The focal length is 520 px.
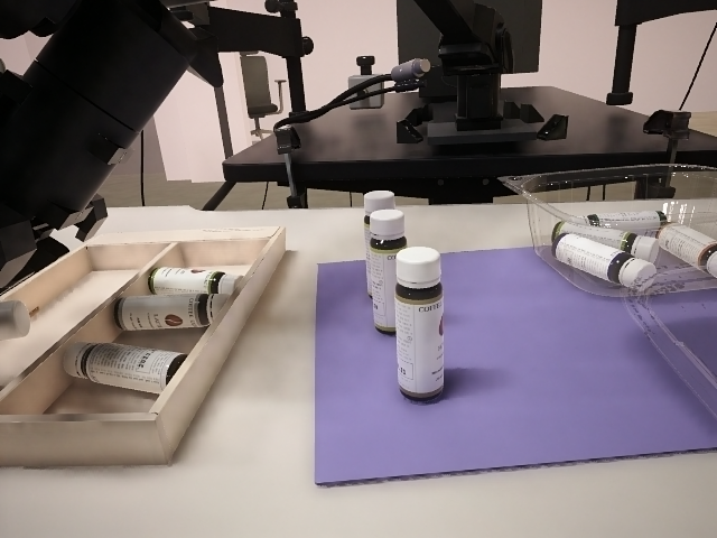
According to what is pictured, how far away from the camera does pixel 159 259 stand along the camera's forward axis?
0.431 metres

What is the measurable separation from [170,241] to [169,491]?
28.4cm

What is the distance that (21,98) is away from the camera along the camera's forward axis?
0.243 m

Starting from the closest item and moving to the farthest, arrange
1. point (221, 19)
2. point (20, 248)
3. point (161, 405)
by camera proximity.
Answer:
1. point (20, 248)
2. point (161, 405)
3. point (221, 19)

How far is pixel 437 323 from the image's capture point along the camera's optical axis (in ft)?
0.830

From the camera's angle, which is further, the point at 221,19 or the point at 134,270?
the point at 221,19

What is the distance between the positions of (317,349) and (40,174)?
0.176 meters

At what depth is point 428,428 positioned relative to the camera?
251 mm

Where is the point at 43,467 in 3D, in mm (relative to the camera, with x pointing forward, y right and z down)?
(247, -150, 95)

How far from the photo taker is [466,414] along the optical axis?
10.19 inches

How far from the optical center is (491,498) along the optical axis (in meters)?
0.213

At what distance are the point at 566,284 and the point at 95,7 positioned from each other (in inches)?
13.47

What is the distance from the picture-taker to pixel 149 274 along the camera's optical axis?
412 millimetres

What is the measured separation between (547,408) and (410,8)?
1.948m

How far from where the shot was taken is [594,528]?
0.646ft

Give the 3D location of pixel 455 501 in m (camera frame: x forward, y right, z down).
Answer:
(0.213, 0.040, 0.095)

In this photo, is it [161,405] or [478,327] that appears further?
[478,327]
